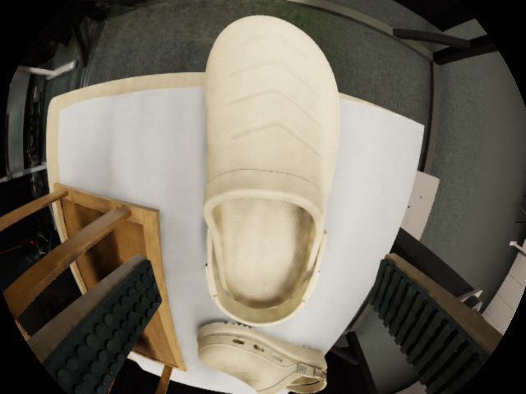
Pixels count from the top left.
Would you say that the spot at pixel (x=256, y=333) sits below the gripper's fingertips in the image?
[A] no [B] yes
B
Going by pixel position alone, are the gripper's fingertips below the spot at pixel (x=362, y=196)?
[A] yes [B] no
A
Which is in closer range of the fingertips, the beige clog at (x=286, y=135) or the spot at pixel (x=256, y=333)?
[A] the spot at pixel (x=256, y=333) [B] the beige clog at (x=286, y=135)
B
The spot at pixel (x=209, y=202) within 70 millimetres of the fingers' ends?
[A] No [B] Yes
B
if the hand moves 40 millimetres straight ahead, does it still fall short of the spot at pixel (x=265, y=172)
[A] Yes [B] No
B
